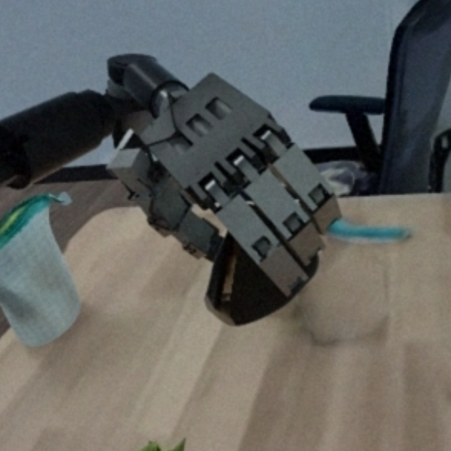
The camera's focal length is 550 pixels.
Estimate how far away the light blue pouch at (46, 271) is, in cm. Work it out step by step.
Real size ≈ 18.3 cm
Opposite edges: (8, 211), (76, 319)
Size in the image = √((76 − 8)² + (319 − 211)²) = 128 px
Distance from the camera = focal length × real size ÷ size in the image = 550 × 18.3 ÷ 128 = 78.6 cm
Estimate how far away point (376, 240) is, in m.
0.828
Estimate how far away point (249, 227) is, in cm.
45.3
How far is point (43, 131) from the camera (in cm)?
55.2
